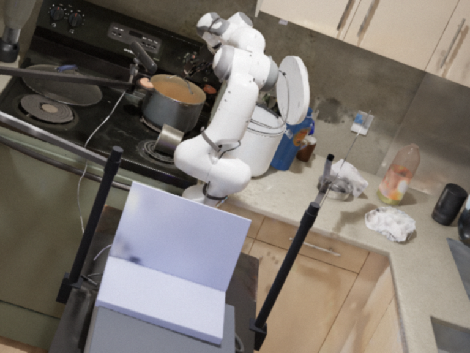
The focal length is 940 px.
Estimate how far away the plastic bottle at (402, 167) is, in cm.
391.9
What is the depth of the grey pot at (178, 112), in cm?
369.3
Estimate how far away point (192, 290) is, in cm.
276.4
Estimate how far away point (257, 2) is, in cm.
345.5
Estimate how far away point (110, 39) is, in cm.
369.4
